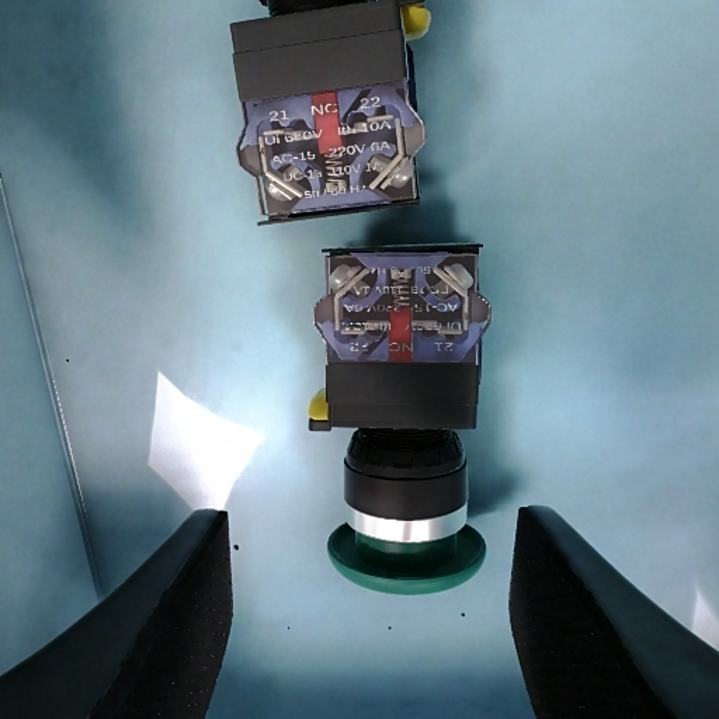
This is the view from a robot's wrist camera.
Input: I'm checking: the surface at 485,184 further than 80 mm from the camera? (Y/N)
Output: Y
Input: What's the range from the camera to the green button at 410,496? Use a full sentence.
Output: The camera sees the green button at 410,496 at a depth of 147 mm.
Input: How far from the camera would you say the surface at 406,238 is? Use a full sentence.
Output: In this image, the depth of the surface at 406,238 is roughly 166 mm.
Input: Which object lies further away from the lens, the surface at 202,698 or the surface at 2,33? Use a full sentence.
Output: Of the pair the surface at 202,698 and the surface at 2,33, the one farther out is the surface at 2,33.
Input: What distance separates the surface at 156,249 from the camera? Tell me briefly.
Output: The surface at 156,249 sits 175 mm from the camera.
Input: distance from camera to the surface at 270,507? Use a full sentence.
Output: Seen from the camera, the surface at 270,507 lies at a depth of 187 mm.
